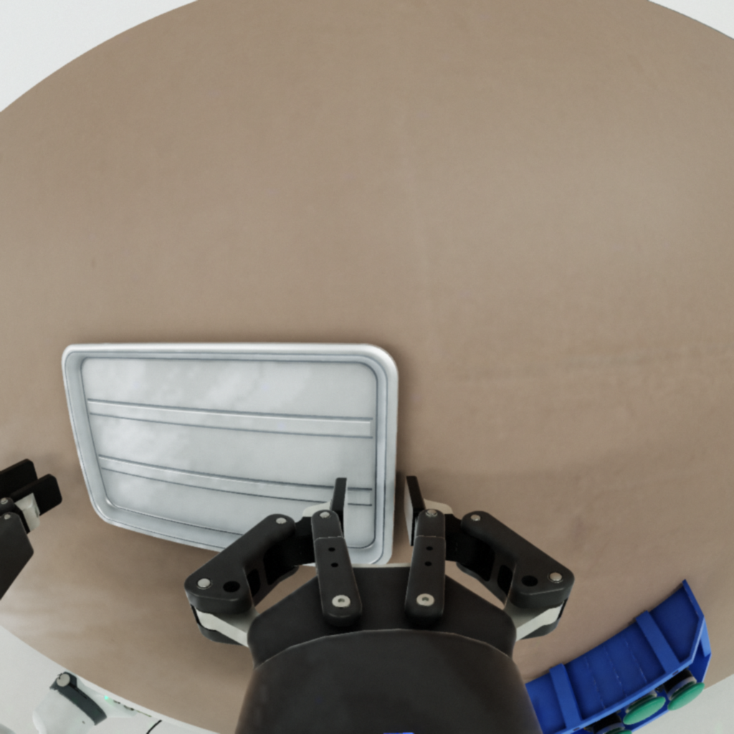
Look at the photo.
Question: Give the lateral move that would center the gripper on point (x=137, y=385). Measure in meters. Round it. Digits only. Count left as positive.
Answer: +0.16

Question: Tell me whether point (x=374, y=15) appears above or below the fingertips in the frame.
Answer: above

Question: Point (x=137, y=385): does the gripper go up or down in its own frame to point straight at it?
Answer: up

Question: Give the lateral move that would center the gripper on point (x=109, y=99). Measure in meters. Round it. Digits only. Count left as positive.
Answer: +0.19

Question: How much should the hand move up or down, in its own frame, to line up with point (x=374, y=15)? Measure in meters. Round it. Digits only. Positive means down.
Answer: -0.28

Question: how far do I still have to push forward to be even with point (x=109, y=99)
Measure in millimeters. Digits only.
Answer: 28

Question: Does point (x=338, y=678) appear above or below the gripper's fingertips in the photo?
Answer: below

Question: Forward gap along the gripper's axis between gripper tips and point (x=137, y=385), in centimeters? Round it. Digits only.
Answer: 3

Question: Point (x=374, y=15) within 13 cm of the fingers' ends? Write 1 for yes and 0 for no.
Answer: 0

